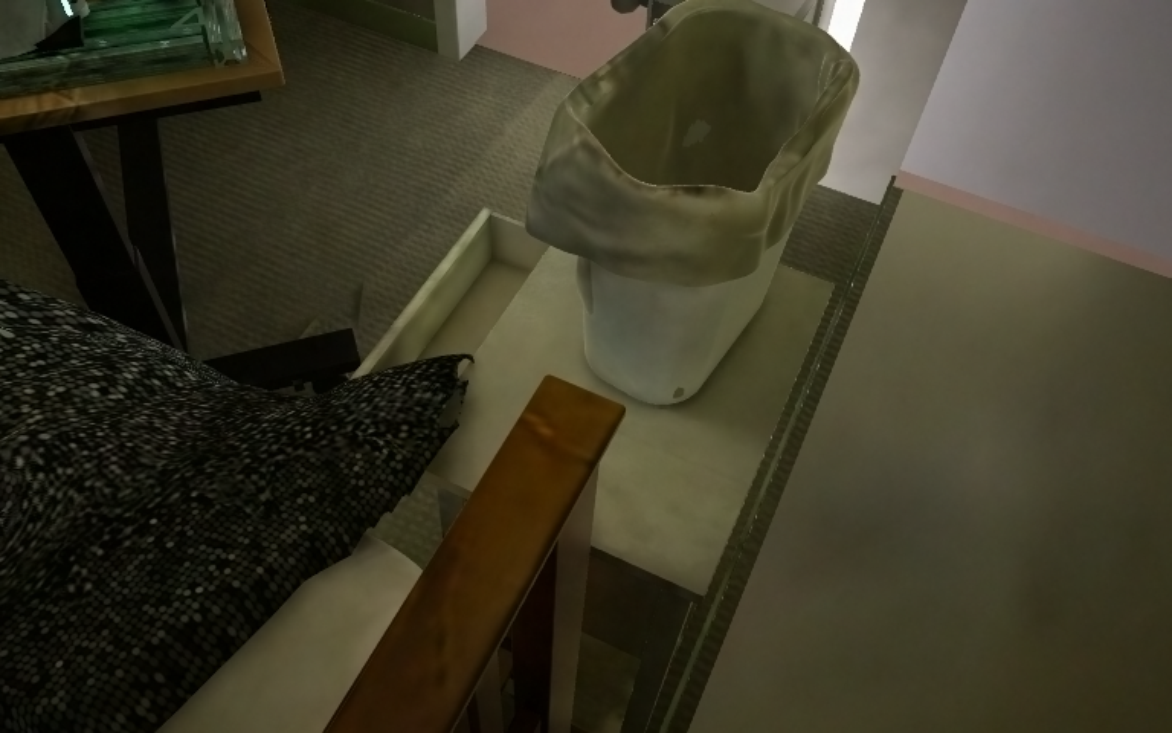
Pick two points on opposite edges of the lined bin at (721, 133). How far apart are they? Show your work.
Physical size ≈ 34.9 cm
Edge pixels: (585, 354), (759, 4)
Size in the image = sqrt((759 - 585)^2 + (354 - 4)^2) = 391 px
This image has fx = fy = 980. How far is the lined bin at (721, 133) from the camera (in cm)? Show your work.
Depth = focal length * physical size / size in the image = 980 * 34.9 / 391 = 87.5 cm
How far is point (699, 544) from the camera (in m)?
0.856
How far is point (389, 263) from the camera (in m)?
1.942
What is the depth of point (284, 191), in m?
2.046
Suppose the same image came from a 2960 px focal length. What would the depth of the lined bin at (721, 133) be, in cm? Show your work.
Depth = focal length * physical size / size in the image = 2960 * 34.9 / 391 = 264.2 cm
